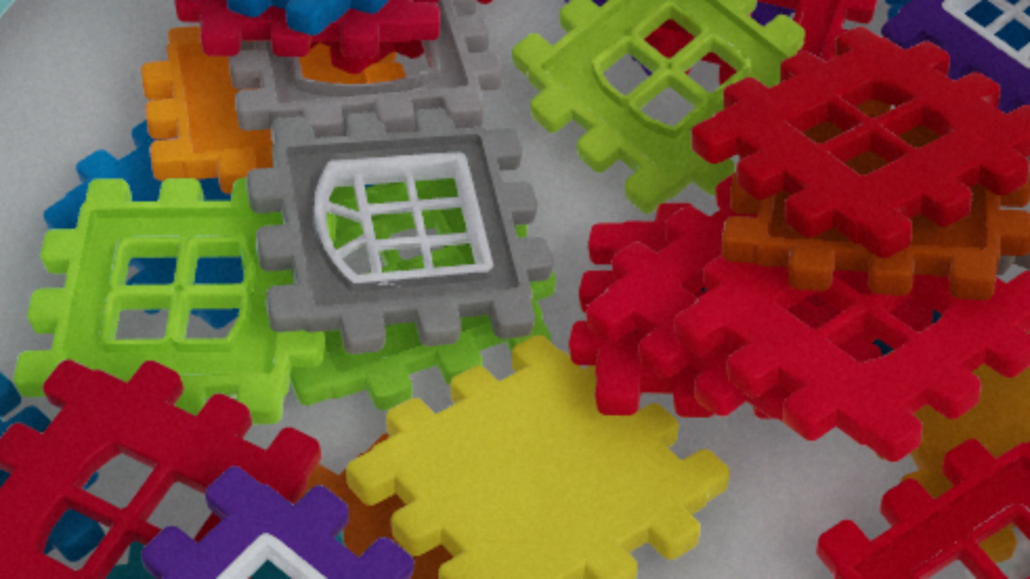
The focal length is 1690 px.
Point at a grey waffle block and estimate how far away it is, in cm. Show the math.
Pixel: (351, 305)
Edges: (256, 242), (536, 213)
Size in the image = √((536 - 256)² + (242 - 213)²) = 281 px
True size ≈ 5.5 cm
Depth = focal length · true size / size in the image = 1690 · 5.5 / 281 = 33.1 cm
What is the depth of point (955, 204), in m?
0.30
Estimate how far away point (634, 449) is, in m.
0.31
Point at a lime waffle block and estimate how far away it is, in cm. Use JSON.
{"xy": [605, 114], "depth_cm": 36.1}
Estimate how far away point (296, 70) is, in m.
0.35
